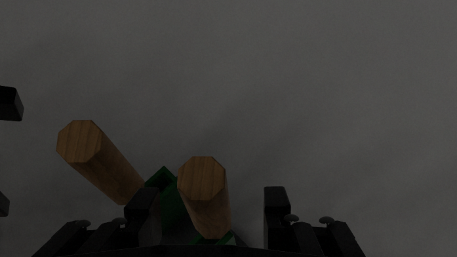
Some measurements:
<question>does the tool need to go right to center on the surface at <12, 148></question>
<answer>No.</answer>
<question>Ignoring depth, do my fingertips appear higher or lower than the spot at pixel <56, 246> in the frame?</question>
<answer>In the frame, the fingertips appear higher than the spot at pixel <56, 246>.</answer>
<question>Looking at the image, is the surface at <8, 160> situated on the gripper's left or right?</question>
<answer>Left for the surface at <8, 160>.</answer>
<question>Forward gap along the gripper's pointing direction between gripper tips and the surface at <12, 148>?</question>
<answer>Around 180 mm forward.</answer>
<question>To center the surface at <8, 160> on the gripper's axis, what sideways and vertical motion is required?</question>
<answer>In the gripper's own frame, pointing the fingers straight at the surface at <8, 160> calls for a shift of 156 mm left and 30 mm down.</answer>
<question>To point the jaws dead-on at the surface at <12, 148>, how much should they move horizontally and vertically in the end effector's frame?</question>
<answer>The gripper should go 154 mm left and 22 mm down.</answer>
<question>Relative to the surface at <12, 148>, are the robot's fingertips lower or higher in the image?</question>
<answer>In the image, the robot's fingertips appear lower than the surface at <12, 148>.</answer>
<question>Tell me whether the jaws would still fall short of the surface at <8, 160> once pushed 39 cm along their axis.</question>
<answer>No.</answer>
